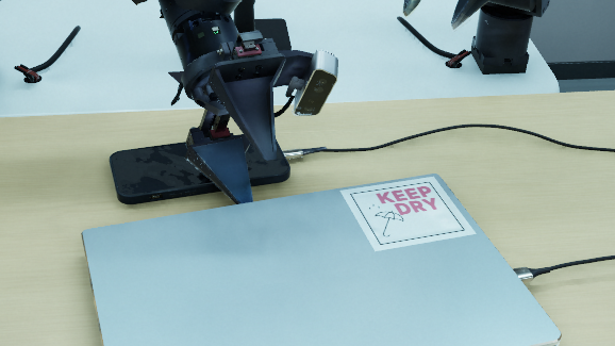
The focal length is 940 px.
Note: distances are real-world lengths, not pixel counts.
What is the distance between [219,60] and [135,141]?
0.619ft

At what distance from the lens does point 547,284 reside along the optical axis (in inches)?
30.12

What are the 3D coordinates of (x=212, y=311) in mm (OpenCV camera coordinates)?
(-71, 103, 695)

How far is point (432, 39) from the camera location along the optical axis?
115.0 cm

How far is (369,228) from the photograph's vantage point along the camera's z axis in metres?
0.79

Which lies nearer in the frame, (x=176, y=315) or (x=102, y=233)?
(x=176, y=315)

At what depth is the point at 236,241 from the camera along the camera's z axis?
76.6 centimetres

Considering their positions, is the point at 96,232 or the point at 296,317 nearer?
the point at 296,317

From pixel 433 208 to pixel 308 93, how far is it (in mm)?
150

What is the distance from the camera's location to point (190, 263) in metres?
0.74

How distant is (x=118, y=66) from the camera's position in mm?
1075

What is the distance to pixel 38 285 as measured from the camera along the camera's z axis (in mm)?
750

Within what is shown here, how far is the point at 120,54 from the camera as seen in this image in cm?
109.8

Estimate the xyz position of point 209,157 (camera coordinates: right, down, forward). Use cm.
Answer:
(-8.8, -1.4, 83.3)

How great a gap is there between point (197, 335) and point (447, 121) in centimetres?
41.9

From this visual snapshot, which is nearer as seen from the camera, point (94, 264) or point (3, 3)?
point (94, 264)

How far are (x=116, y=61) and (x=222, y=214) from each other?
0.36 metres

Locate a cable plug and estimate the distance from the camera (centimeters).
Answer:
[293, 154], 90.7 centimeters
